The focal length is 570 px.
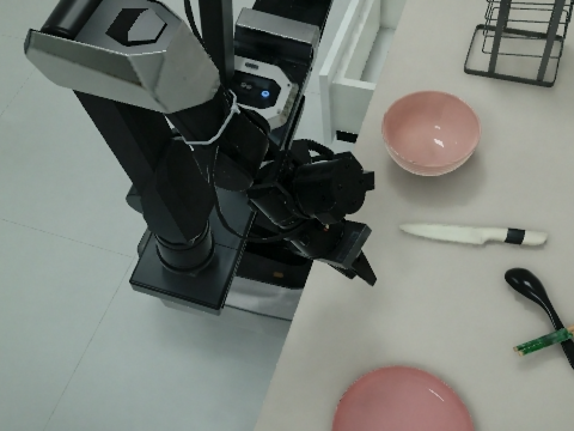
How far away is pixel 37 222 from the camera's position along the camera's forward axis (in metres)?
1.922

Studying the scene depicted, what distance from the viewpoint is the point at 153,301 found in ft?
5.669

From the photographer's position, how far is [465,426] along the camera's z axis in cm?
70.2

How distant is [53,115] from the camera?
7.110 feet

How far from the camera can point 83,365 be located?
1.646 metres

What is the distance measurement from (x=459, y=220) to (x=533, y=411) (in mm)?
280

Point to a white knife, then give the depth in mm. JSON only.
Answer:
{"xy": [429, 230], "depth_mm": 850}

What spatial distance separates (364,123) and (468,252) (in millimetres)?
283

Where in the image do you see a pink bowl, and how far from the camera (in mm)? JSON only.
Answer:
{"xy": [415, 126], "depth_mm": 936}

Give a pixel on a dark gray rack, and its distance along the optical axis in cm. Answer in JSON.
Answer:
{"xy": [551, 28], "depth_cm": 87.6}

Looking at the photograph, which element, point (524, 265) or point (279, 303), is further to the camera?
point (279, 303)

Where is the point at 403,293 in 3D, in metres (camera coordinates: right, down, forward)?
(0.164, 0.110, 0.811)

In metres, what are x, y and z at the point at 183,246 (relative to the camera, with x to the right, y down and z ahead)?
(-0.143, 0.042, 0.794)

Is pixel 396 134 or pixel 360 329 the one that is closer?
pixel 360 329

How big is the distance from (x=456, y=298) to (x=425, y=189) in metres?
0.183

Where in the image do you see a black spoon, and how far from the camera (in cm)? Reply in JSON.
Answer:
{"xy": [537, 290], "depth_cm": 76.3}

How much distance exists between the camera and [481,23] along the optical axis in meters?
1.066

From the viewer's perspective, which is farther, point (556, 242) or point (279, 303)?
point (279, 303)

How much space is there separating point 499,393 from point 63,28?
25.41 inches

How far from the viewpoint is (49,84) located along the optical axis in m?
2.256

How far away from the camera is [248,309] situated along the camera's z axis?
140.6cm

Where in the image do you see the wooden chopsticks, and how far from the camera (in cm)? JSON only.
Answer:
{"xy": [559, 337], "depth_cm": 73.5}
